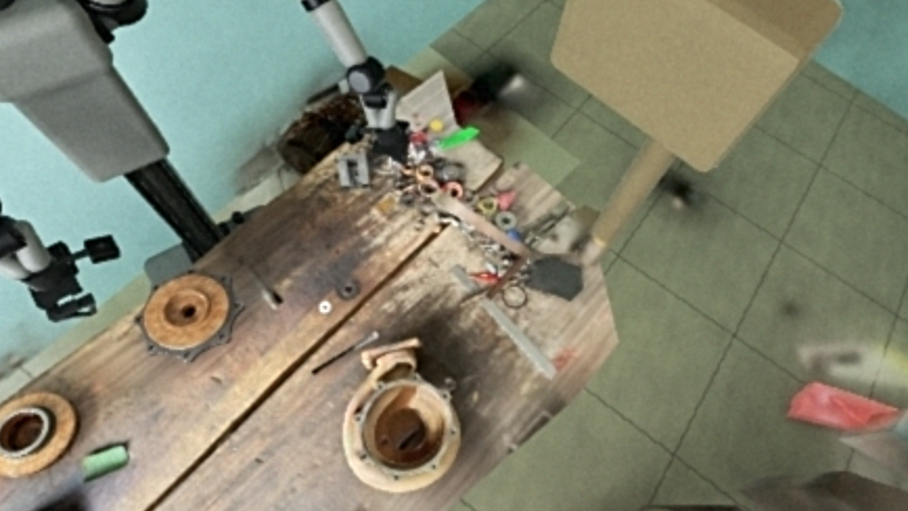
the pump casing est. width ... 20 centimetres
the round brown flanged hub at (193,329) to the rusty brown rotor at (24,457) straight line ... 33 centimetres
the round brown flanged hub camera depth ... 98 centimetres
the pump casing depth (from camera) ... 97 centimetres
